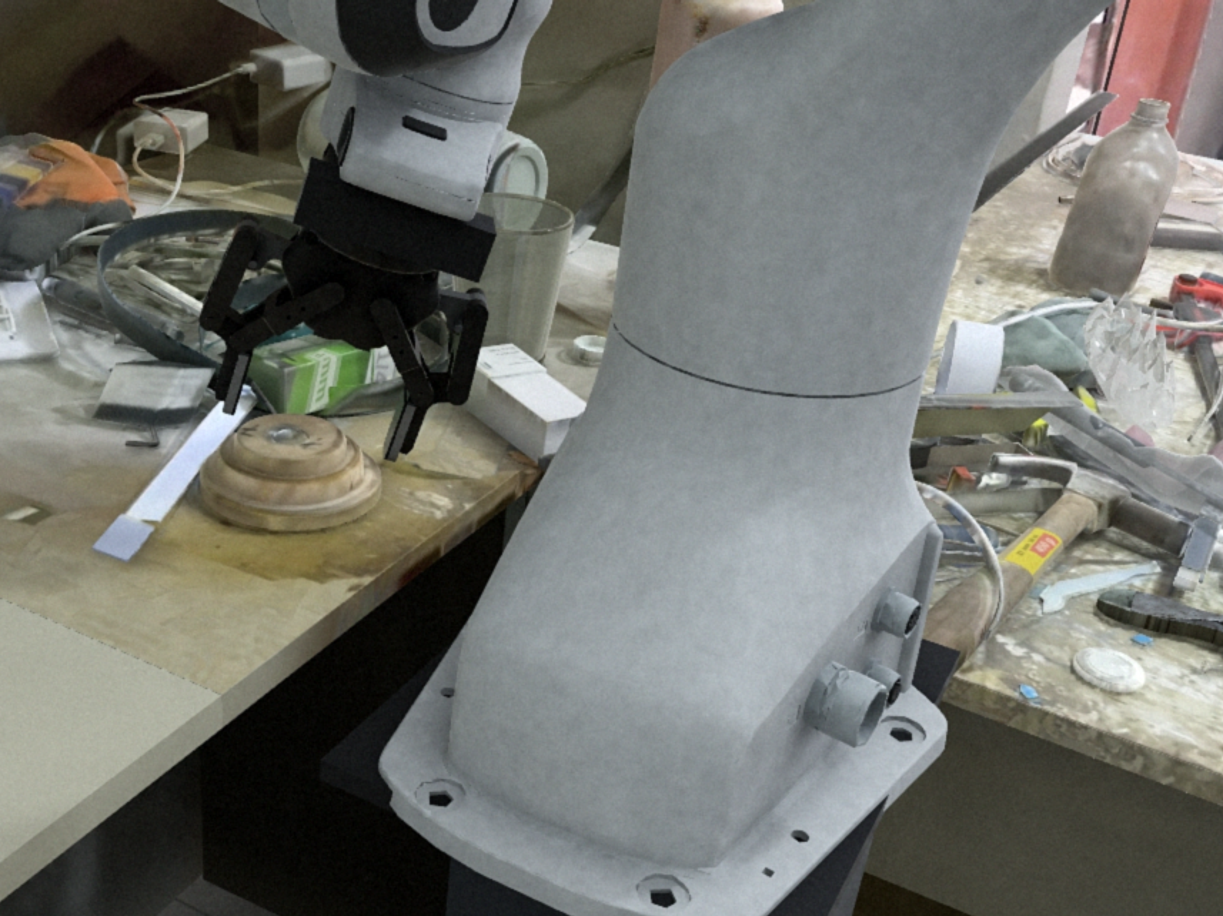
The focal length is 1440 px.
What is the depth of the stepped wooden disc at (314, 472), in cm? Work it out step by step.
True span ≈ 9.6 cm
Endpoints: (199, 472), (381, 472)
Span in pixels = 381 - 199 = 182 px
Distance from the camera = focal length · true span / span in pixels = 1440 · 9.6 / 182 = 76.0 cm
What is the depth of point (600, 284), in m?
1.105
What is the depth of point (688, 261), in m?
0.447
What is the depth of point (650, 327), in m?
0.468
